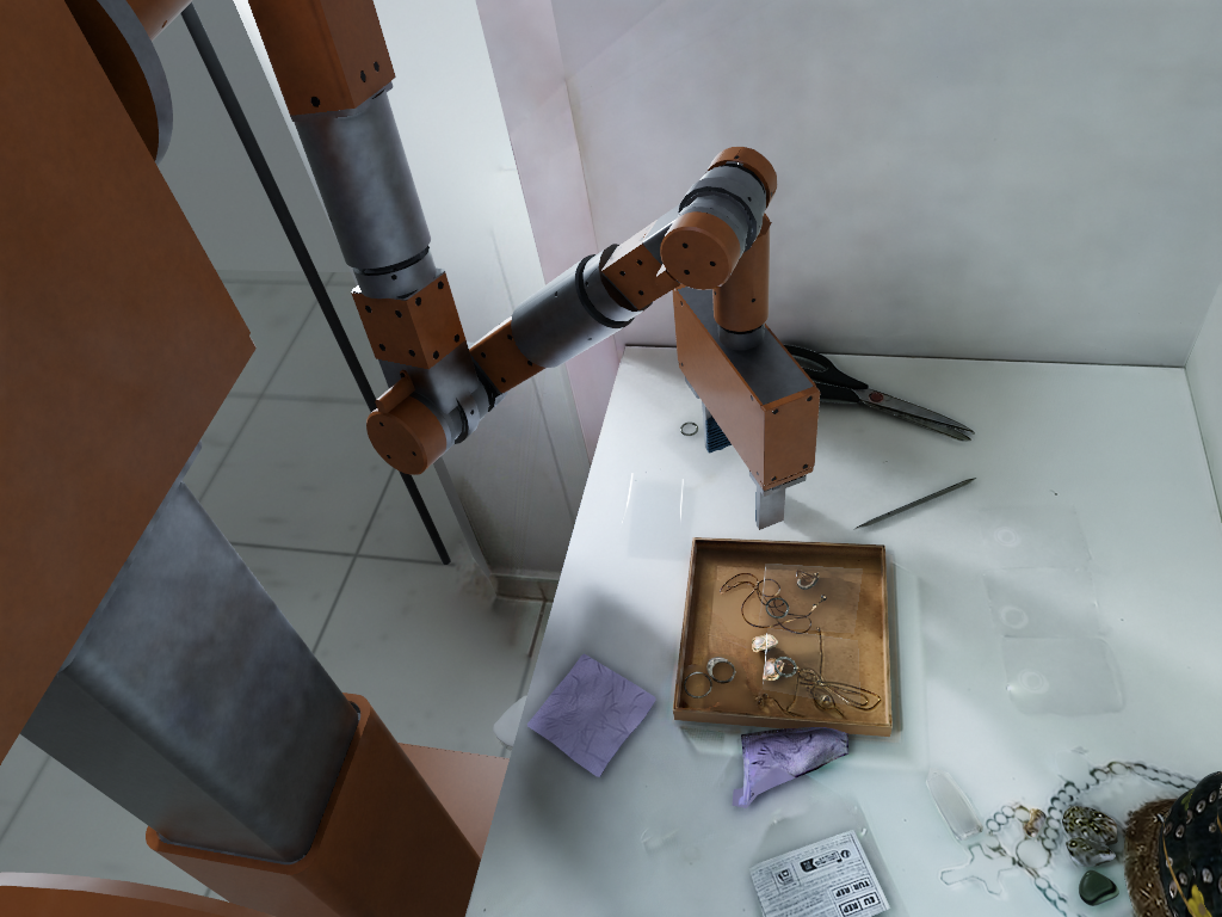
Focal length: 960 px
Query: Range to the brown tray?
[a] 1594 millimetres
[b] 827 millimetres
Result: [b]
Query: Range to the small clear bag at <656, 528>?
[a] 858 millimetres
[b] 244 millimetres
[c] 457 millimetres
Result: [a]
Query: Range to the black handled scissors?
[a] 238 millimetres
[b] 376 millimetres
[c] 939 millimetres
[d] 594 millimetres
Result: [c]
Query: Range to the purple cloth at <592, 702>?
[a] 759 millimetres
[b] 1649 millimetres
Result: [a]
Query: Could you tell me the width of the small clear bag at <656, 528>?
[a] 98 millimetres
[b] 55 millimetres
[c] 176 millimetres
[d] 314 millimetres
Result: [b]
